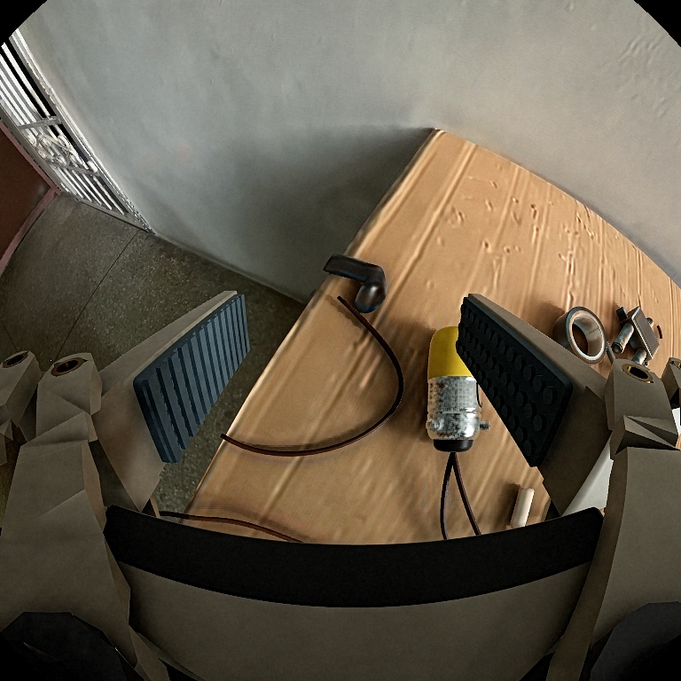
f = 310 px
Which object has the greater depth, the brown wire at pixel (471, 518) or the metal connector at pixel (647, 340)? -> the metal connector
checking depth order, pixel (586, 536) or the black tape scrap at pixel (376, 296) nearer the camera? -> pixel (586, 536)
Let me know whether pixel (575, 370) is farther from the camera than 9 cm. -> no
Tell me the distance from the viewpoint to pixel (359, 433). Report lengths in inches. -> 6.5 in
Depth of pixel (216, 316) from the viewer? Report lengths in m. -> 0.072 m
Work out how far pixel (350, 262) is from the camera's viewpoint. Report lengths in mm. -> 194 mm
